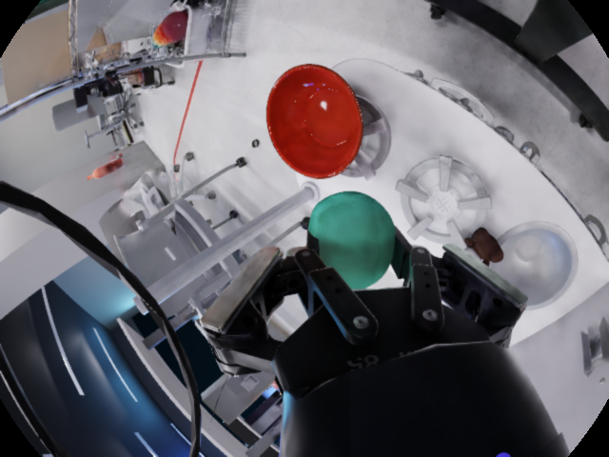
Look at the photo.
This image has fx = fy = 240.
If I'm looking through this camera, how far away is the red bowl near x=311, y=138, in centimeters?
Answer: 36 centimeters
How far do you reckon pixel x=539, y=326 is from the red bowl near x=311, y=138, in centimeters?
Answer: 51 centimeters
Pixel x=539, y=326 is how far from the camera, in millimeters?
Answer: 248 millimeters
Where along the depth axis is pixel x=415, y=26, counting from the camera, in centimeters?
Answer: 47 centimeters
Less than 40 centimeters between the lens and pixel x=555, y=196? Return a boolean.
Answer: true
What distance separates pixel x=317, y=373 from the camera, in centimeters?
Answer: 6 centimeters
